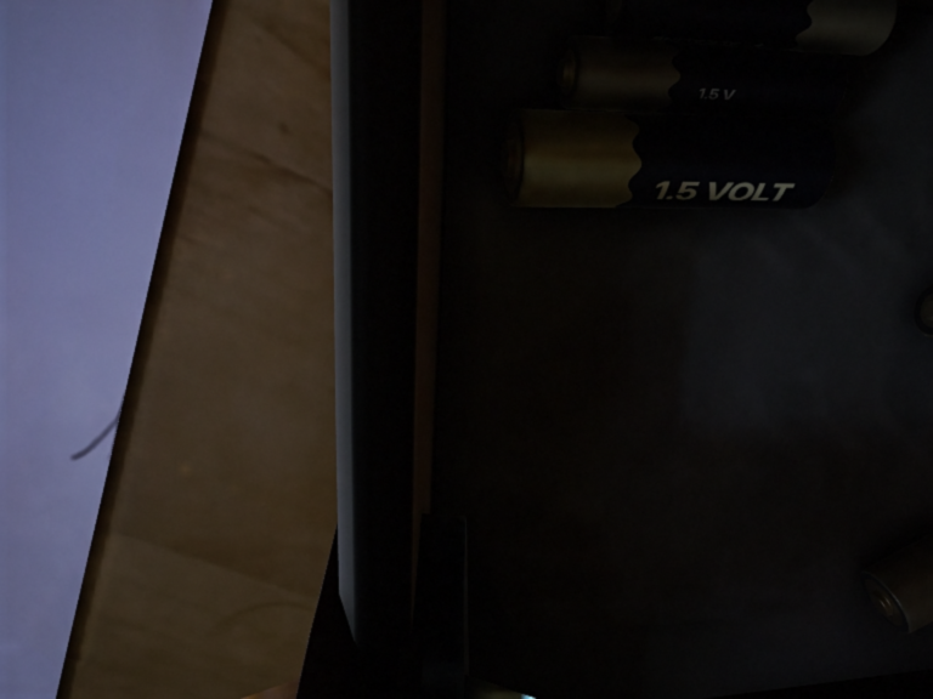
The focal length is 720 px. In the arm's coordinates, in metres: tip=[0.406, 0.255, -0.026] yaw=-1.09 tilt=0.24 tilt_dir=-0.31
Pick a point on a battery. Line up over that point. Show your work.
Battery: at (717, 79)
Going straight down, the gripper lands at: (382, 412)
Offset right in the image ≈ 0.050 m
Offset up in the image ≈ 0.065 m
Image right, in the arm's axes = (cos(yaw), sin(yaw)) = (cos(-1.09), sin(-1.09)) = (0.462, -0.887)
Image up, in the arm's axes = (-sin(yaw), cos(yaw)) = (0.887, 0.462)
Move = offset right * image right + offset up * image up = 0.050 * (0.462, -0.887) + 0.065 * (0.887, 0.462) = (0.081, -0.014) m
Goal = tip + move = (0.406, 0.255) + (0.081, -0.014) = (0.487, 0.241) m
Length of the move = sqrt(0.081^2 + (-0.014)^2) = 0.082 m
Lined up already (within 0.02 m)? 0.082 >= 0.02, so no
